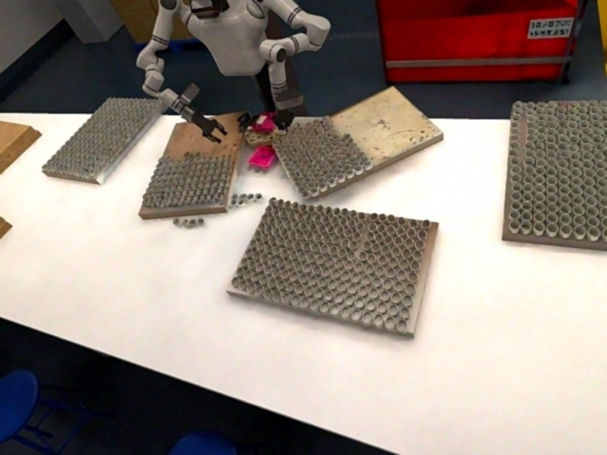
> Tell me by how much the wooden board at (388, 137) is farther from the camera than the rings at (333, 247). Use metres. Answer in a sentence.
Relative to the rings at (333, 247), the wooden board at (388, 137) is further back by 0.25 metres.
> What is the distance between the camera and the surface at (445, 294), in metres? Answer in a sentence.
The camera sees the surface at (445, 294) at a depth of 1.15 metres.
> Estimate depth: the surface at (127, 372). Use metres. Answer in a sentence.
In camera coordinates, the surface at (127, 372) has a depth of 2.19 metres.
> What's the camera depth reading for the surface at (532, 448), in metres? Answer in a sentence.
Relative to the camera, the surface at (532, 448) sits at a depth of 0.89 metres.
